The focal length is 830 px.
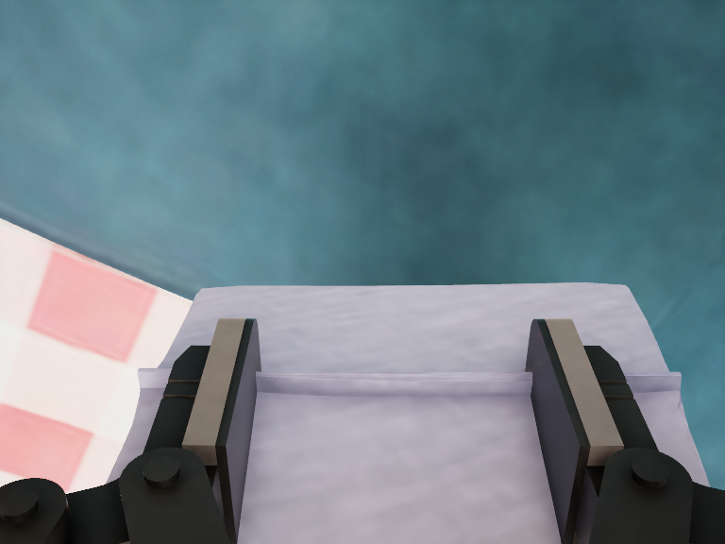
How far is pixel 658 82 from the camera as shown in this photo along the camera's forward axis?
0.262 metres

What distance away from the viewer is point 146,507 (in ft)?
0.370

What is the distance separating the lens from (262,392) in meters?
0.159

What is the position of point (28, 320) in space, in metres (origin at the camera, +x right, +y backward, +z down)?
(-0.125, -0.313, 0.018)

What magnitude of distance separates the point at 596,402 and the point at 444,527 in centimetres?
3.3

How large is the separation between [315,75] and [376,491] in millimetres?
154

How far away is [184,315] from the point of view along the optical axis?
311 millimetres

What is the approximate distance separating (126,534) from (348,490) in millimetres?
42

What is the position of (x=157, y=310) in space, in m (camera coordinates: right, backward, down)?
(-0.076, -0.310, 0.014)

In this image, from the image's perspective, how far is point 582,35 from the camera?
0.253 m

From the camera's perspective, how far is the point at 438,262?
0.980 feet

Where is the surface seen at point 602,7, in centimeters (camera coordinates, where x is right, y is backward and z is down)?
(7.2, -24.9, -7.9)

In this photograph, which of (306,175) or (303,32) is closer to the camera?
(303,32)

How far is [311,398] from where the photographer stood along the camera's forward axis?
15.8 cm

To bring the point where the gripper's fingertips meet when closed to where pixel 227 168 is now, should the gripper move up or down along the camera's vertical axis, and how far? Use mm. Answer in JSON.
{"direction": "up", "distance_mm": 53}

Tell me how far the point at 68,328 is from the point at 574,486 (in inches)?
9.26

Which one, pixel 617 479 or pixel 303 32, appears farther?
pixel 303 32

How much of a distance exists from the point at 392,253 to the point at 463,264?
0.086 feet

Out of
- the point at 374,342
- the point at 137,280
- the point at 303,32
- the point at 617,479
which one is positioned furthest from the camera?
the point at 137,280

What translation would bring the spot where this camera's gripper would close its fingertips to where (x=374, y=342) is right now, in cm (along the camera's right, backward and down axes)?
(-0.4, -1.6, -0.3)

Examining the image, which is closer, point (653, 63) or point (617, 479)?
point (617, 479)

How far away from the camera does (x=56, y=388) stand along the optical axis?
331 mm

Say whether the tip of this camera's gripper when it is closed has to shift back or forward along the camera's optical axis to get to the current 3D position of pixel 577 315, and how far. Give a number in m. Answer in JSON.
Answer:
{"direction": "forward", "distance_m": 0.024}

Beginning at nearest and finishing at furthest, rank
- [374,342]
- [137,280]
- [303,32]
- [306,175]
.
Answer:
[374,342] → [303,32] → [306,175] → [137,280]

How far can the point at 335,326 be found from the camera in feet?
0.593

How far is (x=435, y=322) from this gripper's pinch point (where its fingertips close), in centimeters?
2.6
